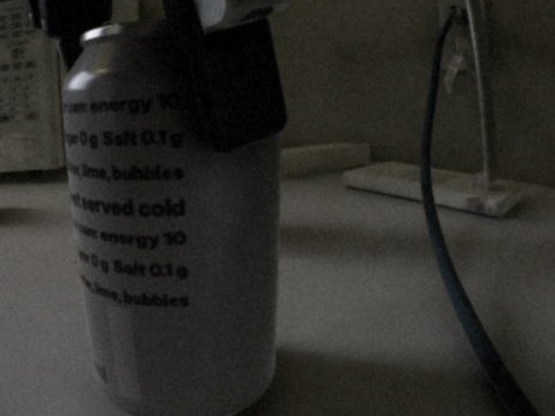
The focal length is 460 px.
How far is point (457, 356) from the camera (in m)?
0.171
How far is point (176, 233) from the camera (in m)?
0.115
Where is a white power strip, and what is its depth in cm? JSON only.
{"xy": [349, 153], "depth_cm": 59.9}
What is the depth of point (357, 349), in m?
0.184
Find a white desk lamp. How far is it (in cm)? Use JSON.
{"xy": [498, 201], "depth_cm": 35.4}
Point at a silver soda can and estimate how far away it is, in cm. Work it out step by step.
Location: (180, 329)
Opposite edges: (73, 230), (279, 214)
Apparent size = √((279 − 73)² + (230 − 214)²) = 207 px
Physical size ≈ 5.9 cm
Depth = focal length × physical size / apparent size = 460 × 5.9 / 207 = 13.1 cm
